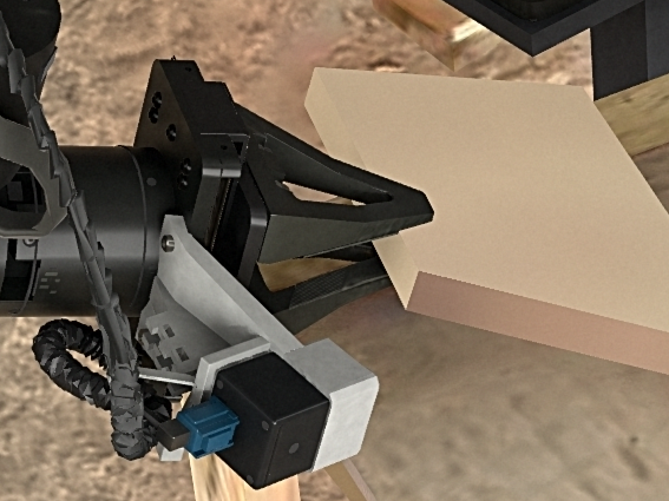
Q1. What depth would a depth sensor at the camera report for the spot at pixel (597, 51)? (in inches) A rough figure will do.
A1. 57 inches

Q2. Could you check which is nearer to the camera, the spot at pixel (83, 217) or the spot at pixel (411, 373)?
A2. The spot at pixel (83, 217)

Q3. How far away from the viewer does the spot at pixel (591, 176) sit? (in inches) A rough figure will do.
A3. 42 inches

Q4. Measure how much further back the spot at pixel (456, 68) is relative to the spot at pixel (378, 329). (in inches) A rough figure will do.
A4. 57 inches

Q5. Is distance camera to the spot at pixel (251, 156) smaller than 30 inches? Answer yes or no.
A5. No

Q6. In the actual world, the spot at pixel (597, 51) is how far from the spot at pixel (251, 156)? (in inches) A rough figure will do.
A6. 19 inches

